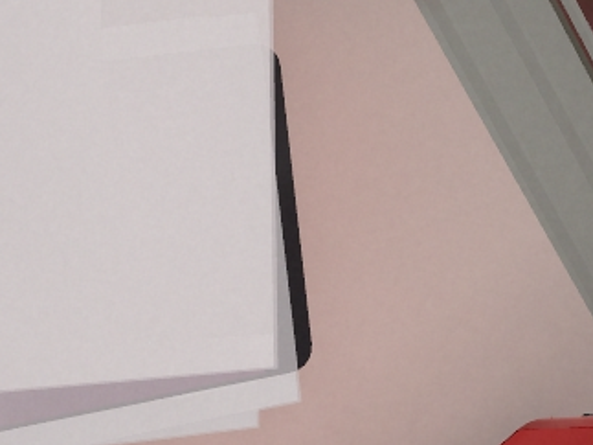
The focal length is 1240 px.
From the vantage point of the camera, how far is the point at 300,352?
0.283 m

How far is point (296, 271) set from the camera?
0.281 m

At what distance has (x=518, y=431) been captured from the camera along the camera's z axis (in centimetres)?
36.2

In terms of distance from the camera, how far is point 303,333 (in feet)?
0.927

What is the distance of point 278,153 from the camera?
0.908ft

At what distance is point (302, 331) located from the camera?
0.282 m

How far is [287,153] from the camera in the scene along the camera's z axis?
10.93 inches

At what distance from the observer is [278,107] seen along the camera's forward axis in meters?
0.276

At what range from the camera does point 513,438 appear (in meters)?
0.360
